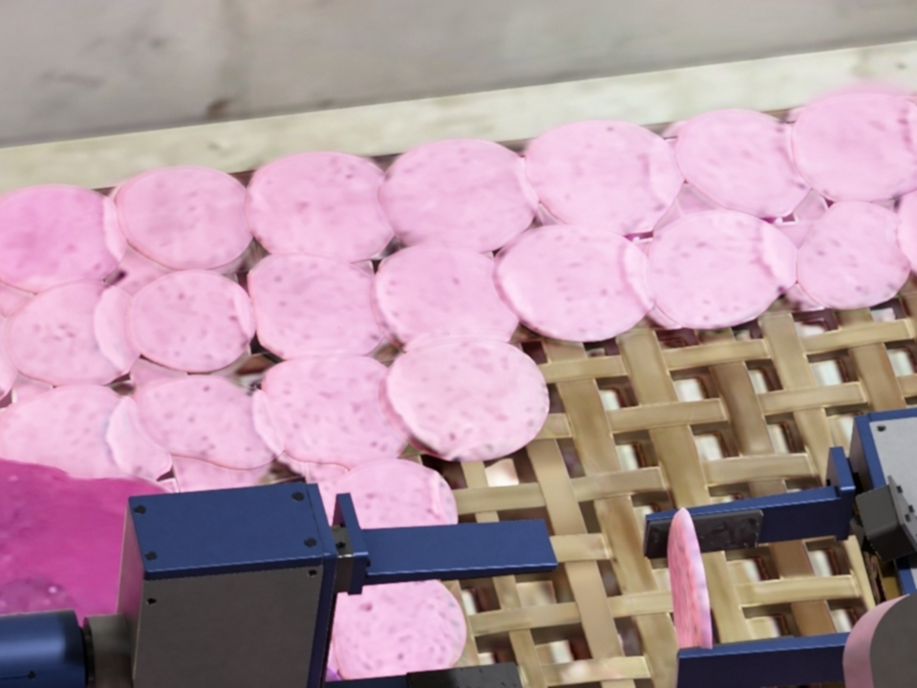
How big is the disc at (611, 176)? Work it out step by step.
Real size ≈ 8.5 cm
Edges: (524, 158), (680, 191)
Apparent size = √((680 - 524)² + (191 - 158)²) = 159 px
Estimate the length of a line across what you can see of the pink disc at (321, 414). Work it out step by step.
Real size ≈ 5.4 cm
Edges: (278, 427), (378, 399)
Apparent size = √((378 - 278)² + (427 - 399)²) = 104 px
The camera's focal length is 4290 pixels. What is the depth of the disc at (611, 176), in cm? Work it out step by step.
Distance = focal length · real size / apparent size = 4290 · 8.5 / 159 = 229.3 cm
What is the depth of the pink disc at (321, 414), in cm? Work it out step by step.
Distance = focal length · real size / apparent size = 4290 · 5.4 / 104 = 222.8 cm
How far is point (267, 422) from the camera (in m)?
2.171
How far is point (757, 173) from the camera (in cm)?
228.7
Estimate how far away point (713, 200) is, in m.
2.280
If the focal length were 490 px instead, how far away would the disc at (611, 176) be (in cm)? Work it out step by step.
Distance = focal length · real size / apparent size = 490 · 8.5 / 159 = 26.2 cm
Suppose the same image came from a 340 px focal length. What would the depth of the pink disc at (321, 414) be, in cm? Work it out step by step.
Distance = focal length · real size / apparent size = 340 · 5.4 / 104 = 17.7 cm
